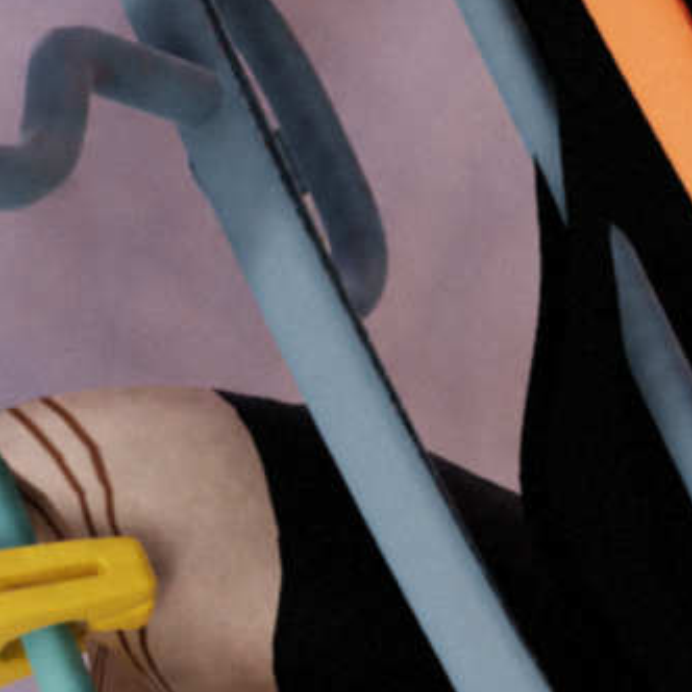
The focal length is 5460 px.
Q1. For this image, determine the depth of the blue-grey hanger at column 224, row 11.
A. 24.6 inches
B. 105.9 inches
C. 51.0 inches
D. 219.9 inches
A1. A

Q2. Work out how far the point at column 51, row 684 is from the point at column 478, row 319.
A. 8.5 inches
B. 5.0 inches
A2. A

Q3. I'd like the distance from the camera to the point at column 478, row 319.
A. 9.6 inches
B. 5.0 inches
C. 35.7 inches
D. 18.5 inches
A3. C

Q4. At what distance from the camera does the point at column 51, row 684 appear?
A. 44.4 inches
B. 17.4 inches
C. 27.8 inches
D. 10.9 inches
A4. C

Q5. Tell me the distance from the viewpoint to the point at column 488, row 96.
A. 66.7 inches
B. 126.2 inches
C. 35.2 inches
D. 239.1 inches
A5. C

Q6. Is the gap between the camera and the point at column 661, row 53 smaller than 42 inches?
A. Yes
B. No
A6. A

